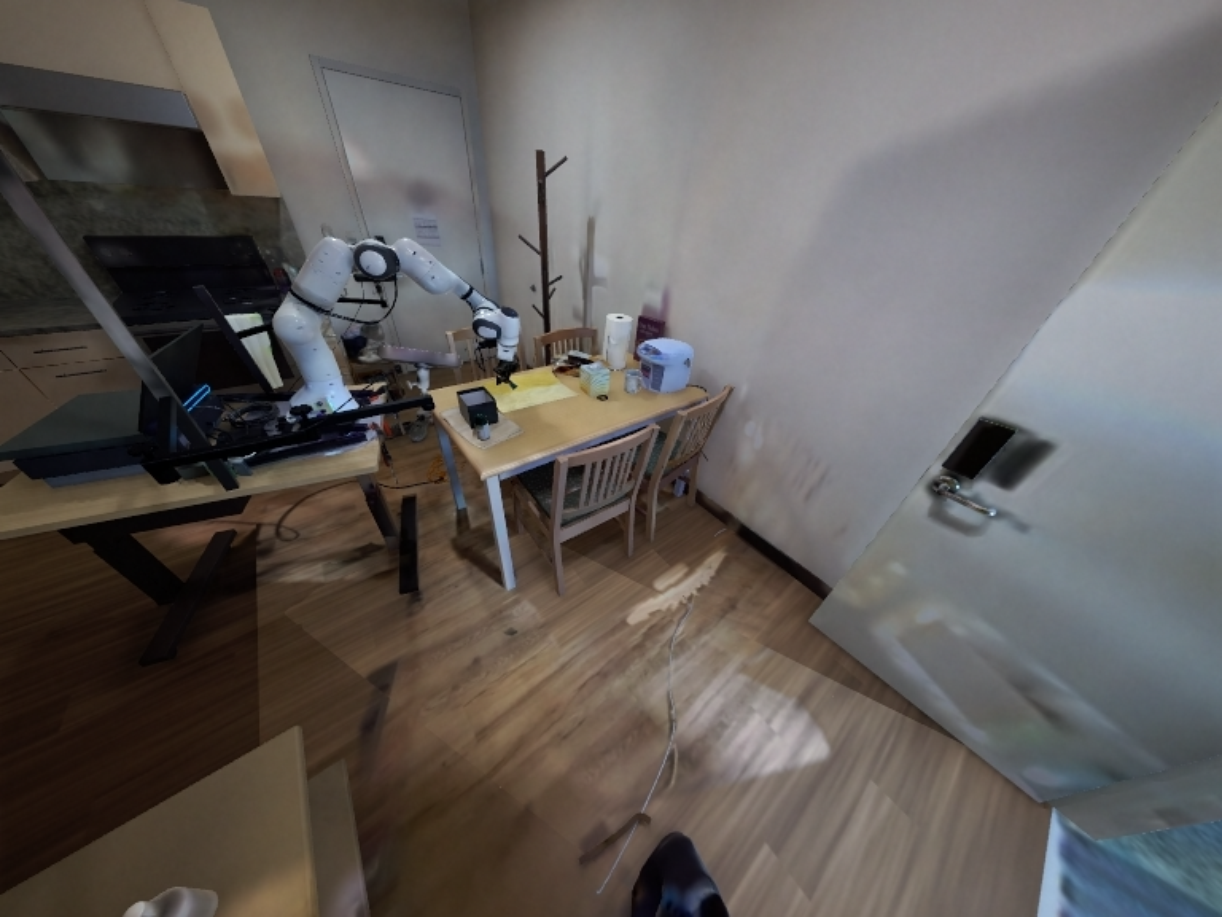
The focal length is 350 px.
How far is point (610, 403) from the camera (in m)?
1.784
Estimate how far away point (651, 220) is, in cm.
194.2
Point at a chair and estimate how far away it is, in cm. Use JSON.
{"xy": [707, 413], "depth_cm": 170.2}
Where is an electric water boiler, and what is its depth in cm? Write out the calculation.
Position in the image: (661, 371)
Edges: (665, 339), (665, 393)
Size in pixels = 393 − 339 = 54 px
Real size ≈ 27.7 cm
Distance = focal length × real size / size in pixels = 350 × 27.7 / 54 = 179.5 cm
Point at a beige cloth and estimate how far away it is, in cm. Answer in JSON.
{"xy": [503, 430], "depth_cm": 150.3}
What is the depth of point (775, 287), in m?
1.546
